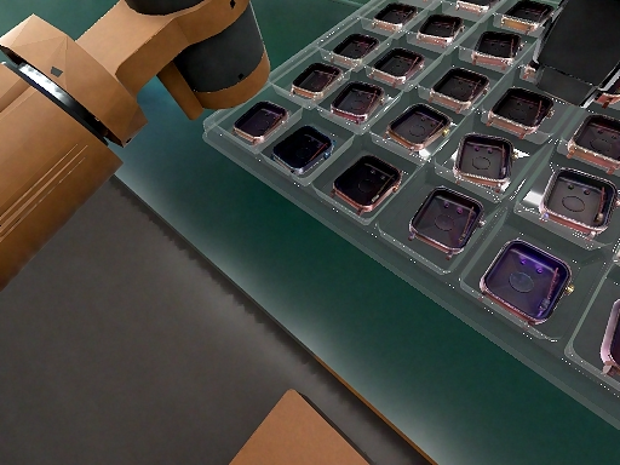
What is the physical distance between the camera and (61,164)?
13.4cm

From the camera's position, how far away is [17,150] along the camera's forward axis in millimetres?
123

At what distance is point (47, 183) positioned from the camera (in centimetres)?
13.4

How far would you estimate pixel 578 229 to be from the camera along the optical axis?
19.3cm

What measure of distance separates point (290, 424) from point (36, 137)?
0.53 meters

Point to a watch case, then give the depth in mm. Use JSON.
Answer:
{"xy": [448, 231], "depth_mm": 206}

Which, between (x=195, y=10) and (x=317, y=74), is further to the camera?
(x=317, y=74)

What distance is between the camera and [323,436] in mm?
493

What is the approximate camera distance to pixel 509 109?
258 mm

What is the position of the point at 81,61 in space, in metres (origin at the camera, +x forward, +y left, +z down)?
(0.134, 0.099, -0.074)

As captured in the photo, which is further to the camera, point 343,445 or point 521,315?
point 343,445

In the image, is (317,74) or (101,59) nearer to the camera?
(101,59)

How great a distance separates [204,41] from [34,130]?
9.7 cm

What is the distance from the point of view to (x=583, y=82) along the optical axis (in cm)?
17.5

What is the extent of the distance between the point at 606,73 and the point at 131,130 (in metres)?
0.24

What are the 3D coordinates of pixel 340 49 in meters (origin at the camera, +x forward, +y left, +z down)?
(0.328, -0.033, -0.195)

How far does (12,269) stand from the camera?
0.14 m

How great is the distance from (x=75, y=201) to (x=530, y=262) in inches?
10.04
